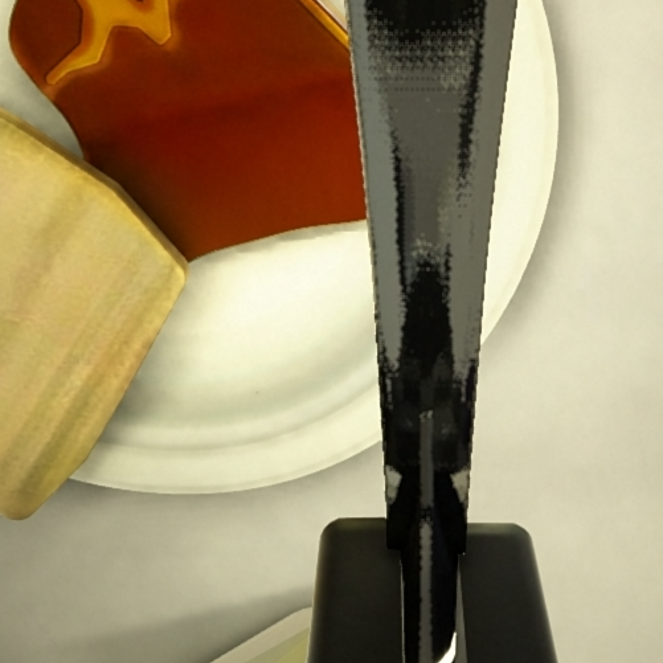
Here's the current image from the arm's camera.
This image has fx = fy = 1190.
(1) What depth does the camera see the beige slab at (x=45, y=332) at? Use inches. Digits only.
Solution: 9.2
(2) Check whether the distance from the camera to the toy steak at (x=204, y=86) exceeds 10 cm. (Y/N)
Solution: Y
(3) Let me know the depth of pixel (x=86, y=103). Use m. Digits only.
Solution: 0.224
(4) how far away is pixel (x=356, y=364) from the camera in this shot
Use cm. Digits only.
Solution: 24.3
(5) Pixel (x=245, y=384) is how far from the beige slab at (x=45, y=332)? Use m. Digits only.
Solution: 0.043
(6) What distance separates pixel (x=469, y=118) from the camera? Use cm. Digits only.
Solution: 8.8
